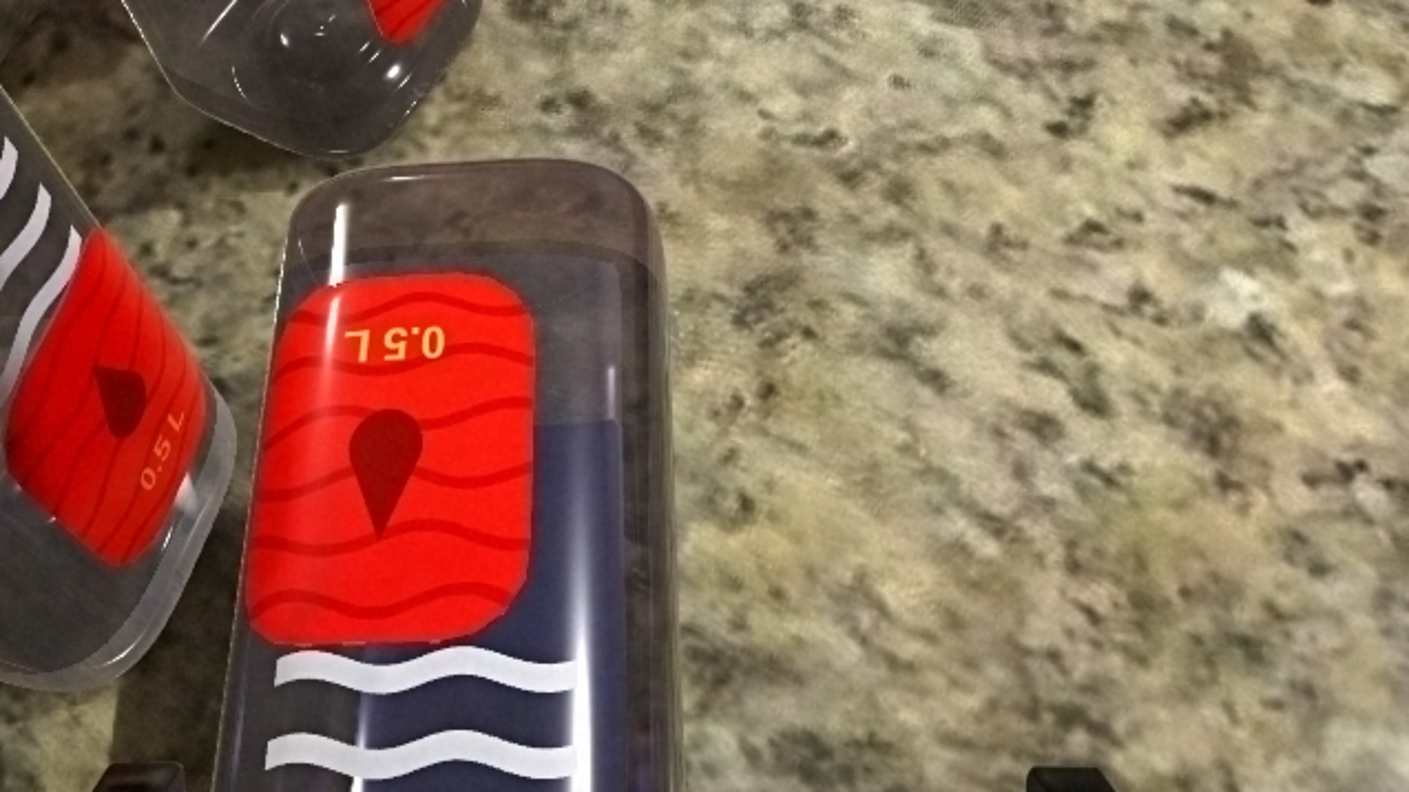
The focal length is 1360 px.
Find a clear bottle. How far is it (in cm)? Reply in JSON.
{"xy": [408, 682], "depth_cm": 16.7}
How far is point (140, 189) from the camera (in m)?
0.29
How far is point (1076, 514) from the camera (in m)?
0.23
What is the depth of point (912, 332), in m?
0.25
